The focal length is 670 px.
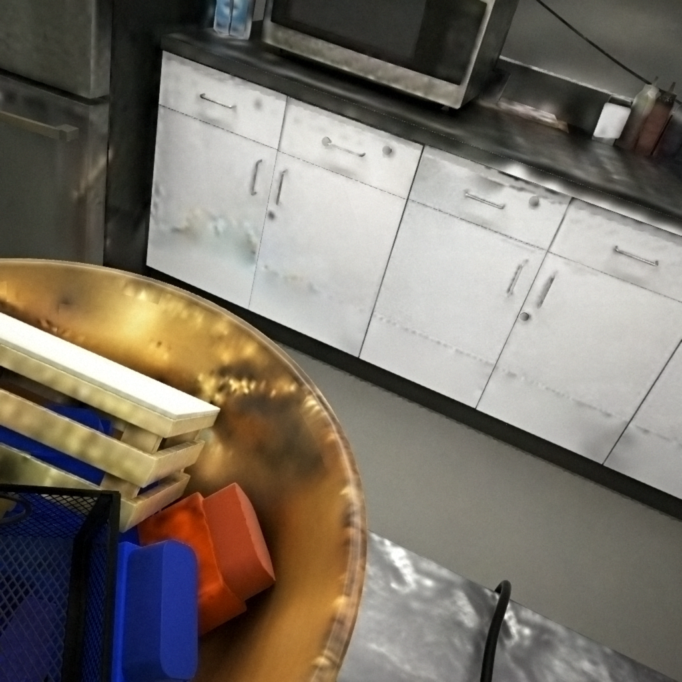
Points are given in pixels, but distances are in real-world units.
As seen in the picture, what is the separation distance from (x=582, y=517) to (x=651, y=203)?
0.89 metres

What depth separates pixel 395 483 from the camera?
186.7 centimetres

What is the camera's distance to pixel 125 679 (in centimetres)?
28.6

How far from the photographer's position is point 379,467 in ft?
6.25

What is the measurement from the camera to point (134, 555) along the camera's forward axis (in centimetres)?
31.2

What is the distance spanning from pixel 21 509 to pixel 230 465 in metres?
0.12

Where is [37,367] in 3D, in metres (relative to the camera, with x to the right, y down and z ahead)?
(-0.143, 0.013, 0.317)

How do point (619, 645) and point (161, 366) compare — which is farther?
point (619, 645)

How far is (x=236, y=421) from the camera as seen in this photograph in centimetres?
42.5

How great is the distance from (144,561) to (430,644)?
17.9cm

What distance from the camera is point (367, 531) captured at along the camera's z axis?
44.5 centimetres

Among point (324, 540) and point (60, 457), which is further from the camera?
point (60, 457)

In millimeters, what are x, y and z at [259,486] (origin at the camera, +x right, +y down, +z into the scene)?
(-49, 87, 400)

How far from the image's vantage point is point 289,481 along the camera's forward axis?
1.254 feet

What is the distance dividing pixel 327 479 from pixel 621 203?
58.90 inches

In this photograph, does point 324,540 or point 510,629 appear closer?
point 324,540

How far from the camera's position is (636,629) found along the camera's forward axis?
165.3 centimetres
